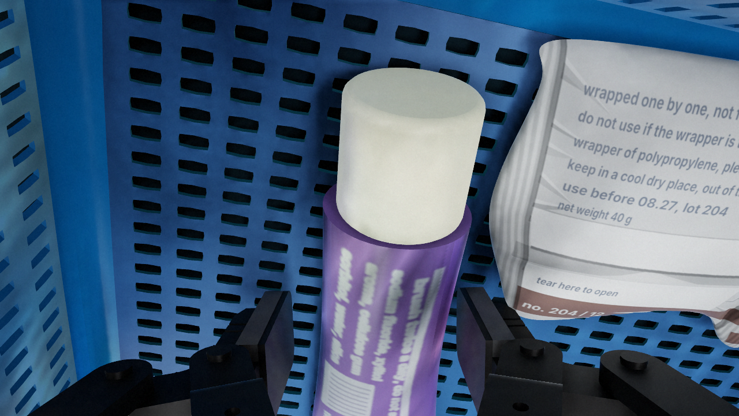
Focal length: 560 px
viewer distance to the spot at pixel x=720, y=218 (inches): 5.2
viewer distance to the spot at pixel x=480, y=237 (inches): 6.4
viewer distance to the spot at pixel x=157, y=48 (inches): 5.2
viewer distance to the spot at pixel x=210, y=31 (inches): 5.1
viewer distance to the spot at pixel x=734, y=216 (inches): 5.2
